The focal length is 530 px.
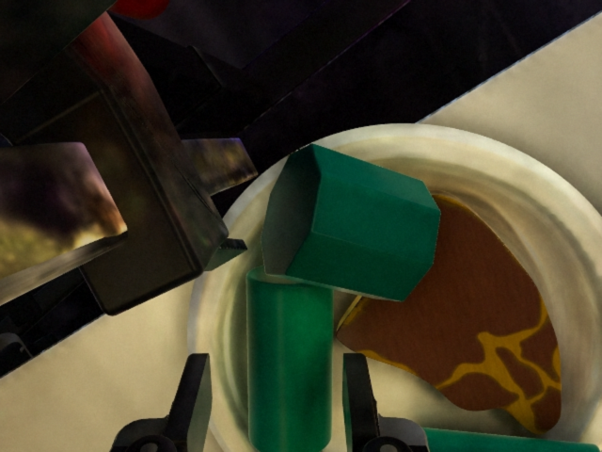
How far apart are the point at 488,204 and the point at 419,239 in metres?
0.044

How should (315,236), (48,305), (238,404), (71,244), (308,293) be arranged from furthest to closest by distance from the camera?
1. (48,305)
2. (238,404)
3. (308,293)
4. (315,236)
5. (71,244)

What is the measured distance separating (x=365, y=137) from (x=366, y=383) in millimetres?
74

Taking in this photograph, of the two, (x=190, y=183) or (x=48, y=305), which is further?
(x=48, y=305)

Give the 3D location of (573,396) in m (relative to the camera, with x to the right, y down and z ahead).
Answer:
(0.095, 0.059, 0.185)

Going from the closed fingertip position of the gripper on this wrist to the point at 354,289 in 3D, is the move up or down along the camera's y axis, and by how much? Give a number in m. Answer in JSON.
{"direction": "up", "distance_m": 0.030}

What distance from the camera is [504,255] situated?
0.172 m

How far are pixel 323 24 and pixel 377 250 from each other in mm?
738

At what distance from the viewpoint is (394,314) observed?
0.183 m

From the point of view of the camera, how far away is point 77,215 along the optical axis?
78mm

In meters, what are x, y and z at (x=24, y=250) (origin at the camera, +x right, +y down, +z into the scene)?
(-0.034, 0.003, 0.065)

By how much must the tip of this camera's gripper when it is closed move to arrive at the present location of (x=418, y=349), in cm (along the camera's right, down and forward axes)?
(4.8, -0.6, 1.4)

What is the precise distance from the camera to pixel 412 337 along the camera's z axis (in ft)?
0.603

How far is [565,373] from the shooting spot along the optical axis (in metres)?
0.188

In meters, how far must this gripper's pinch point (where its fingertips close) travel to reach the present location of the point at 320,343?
0.018

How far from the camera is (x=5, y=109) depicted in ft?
0.280

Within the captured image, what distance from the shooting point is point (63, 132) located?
8.9cm

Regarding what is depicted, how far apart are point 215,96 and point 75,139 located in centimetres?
47.0

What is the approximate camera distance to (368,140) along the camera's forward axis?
0.168 m

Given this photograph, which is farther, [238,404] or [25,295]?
[25,295]

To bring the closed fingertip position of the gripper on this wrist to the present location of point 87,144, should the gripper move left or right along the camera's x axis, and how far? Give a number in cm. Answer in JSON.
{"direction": "left", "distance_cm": 2.8}

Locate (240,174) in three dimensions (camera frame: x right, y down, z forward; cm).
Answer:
(-2.1, -1.8, 18.6)

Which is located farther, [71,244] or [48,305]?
[48,305]

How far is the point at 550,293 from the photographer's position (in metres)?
0.186

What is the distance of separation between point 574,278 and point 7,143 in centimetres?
103.4

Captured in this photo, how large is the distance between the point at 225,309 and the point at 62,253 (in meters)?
0.116

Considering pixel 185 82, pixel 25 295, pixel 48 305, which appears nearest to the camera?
pixel 185 82
